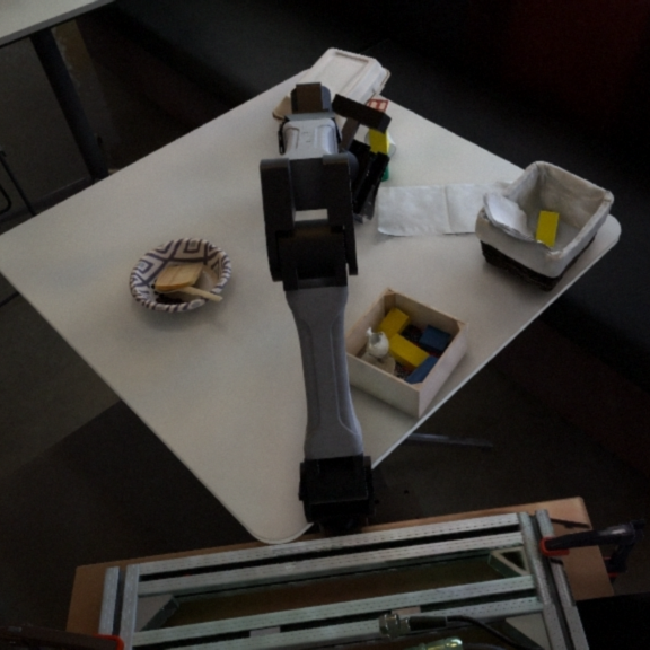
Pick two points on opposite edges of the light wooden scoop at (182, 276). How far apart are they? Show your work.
True size ≈ 6.6 cm
Opposite edges: (156, 279), (199, 275)
Size in pixels = √((199 - 156)² + (279 - 275)²) = 43 px
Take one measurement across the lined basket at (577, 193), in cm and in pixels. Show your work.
True size ≈ 18.9 cm
Opposite edges: (513, 275), (565, 170)
Size in pixels = √((565 - 513)² + (275 - 170)²) = 117 px
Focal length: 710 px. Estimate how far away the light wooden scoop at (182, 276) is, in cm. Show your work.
Distance from the camera = focal length × true size / size in pixels = 710 × 6.6 / 43 = 109.0 cm
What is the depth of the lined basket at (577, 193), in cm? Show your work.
Distance from the camera = focal length × true size / size in pixels = 710 × 18.9 / 117 = 114.7 cm
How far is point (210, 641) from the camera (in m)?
0.757
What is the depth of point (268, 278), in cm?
111.3
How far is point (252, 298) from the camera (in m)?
1.086
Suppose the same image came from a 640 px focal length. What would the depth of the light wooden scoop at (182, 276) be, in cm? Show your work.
Distance from the camera = focal length × true size / size in pixels = 640 × 6.6 / 43 = 98.2 cm
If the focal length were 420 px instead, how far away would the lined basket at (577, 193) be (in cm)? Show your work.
Distance from the camera = focal length × true size / size in pixels = 420 × 18.9 / 117 = 67.8 cm
